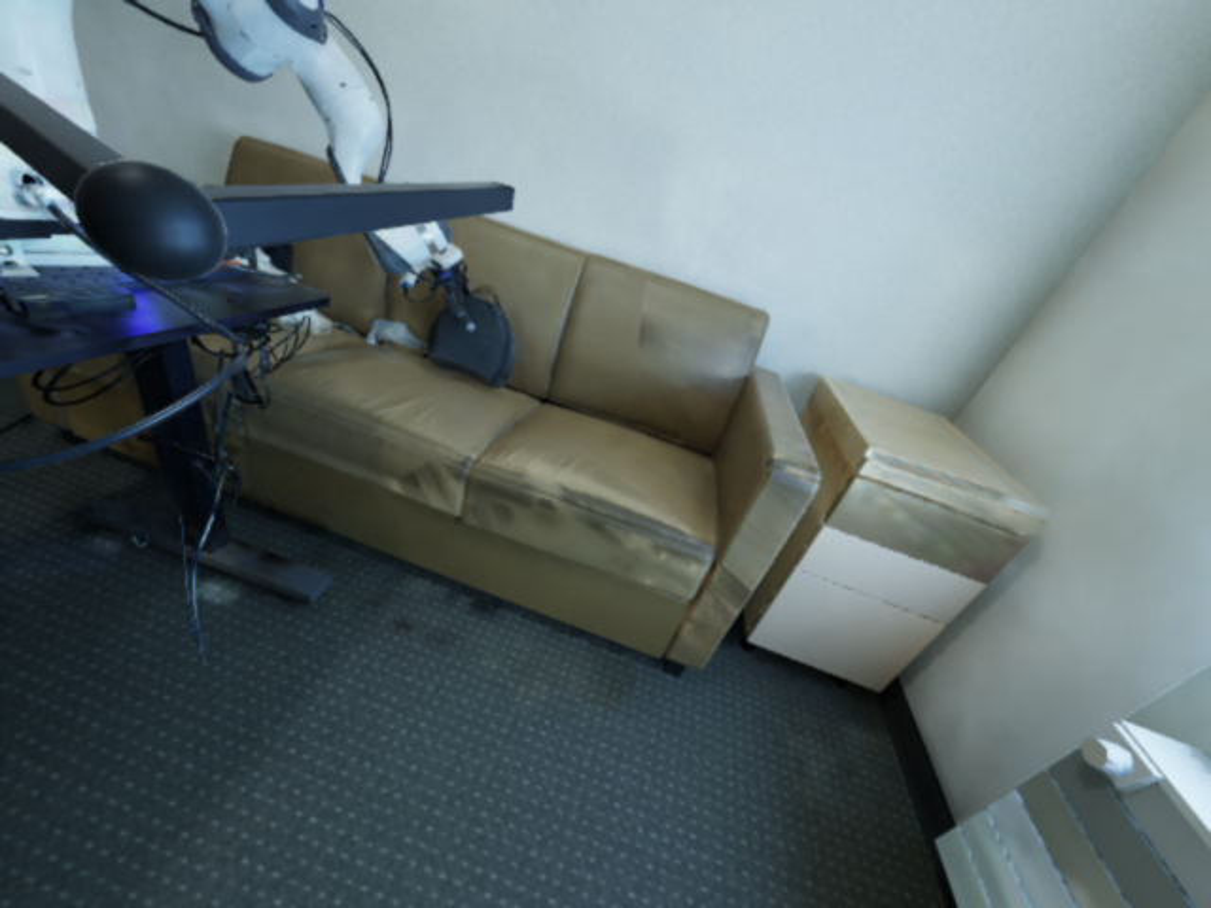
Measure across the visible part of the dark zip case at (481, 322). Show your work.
Real size ≈ 25.3 cm
Opposite edges: (462, 374), (493, 291)
Apparent size = √((493 − 462)² + (374 − 291)²) = 89 px
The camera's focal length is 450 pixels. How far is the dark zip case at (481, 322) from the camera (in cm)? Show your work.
Distance = focal length × real size / apparent size = 450 × 25.3 / 89 = 127.9 cm
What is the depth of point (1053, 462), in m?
1.071
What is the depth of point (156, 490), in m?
1.273
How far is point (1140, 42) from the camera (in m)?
1.012
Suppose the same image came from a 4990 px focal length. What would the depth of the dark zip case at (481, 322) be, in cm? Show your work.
Distance = focal length × real size / apparent size = 4990 × 25.3 / 89 = 1418.5 cm
